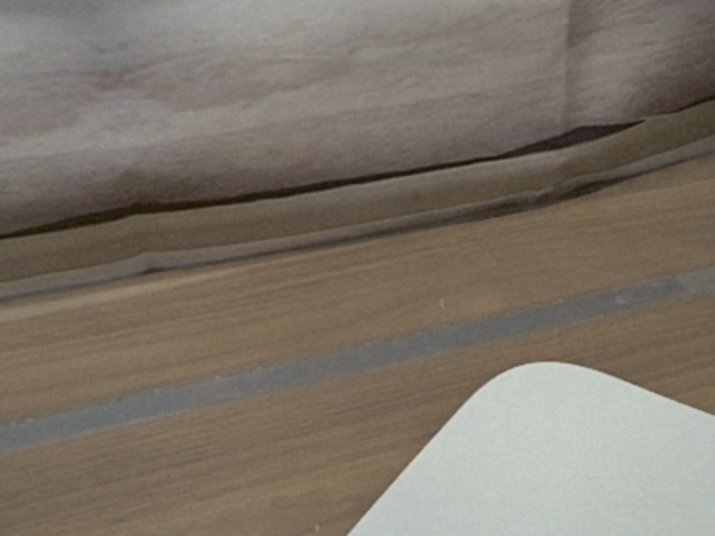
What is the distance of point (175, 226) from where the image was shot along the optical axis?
1.657ft

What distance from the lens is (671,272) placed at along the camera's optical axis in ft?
1.66

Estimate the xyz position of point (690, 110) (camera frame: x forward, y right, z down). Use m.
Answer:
(0.568, 0.202, -0.096)

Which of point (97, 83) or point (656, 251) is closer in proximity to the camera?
point (97, 83)

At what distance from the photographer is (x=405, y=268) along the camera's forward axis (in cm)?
52.5

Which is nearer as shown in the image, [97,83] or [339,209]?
[97,83]

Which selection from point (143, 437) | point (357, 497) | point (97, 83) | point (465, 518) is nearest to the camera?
point (465, 518)

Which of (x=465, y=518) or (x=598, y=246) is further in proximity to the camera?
(x=598, y=246)

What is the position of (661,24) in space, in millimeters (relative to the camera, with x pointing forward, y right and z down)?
(515, 167, -134)

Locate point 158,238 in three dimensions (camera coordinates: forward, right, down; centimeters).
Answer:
(51.2, -10.5, -1.6)

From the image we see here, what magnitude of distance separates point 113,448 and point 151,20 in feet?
0.65

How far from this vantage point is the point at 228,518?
382 mm

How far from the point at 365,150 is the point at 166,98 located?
0.10m

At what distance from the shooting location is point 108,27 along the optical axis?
451mm

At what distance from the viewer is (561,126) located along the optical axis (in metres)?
0.53

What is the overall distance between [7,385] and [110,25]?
0.18 meters

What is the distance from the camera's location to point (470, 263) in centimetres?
52.5

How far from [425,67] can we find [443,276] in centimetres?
11.2

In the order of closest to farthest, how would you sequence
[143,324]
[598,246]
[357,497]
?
[357,497] < [143,324] < [598,246]

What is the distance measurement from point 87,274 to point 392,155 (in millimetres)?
176

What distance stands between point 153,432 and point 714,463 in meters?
0.24

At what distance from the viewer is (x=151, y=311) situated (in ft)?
1.65

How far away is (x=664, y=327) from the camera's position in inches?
18.40
